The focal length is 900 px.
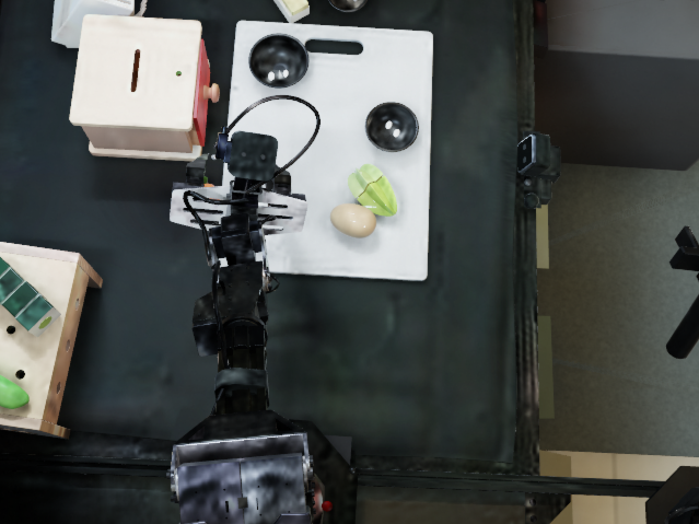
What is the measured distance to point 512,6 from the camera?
4.207 feet

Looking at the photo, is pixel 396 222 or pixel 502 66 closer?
pixel 396 222

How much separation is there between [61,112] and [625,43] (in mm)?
952

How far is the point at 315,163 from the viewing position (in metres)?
1.197

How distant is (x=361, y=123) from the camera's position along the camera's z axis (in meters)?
1.216

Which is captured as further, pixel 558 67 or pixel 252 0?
pixel 558 67

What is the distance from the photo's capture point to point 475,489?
1.082 meters

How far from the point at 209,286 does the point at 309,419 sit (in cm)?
21.4

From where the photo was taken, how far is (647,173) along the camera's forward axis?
2042 mm

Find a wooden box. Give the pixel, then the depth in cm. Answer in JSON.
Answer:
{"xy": [127, 71], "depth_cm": 111.0}

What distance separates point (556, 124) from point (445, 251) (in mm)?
770

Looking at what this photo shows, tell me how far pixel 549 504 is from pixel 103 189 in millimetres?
698

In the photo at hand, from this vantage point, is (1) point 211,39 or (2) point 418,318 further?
(1) point 211,39

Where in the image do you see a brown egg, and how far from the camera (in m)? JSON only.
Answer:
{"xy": [354, 216], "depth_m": 1.135}

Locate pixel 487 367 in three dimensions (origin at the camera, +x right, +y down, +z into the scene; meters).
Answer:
(0.175, 0.134, 1.141)

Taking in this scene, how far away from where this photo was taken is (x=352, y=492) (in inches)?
41.70

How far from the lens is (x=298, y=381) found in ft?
3.695

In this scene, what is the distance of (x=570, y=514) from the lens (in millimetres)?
1825

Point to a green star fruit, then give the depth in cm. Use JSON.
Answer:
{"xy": [369, 189], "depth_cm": 115.2}

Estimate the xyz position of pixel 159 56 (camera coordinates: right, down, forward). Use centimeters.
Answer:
(-23.8, -25.7, 111.7)
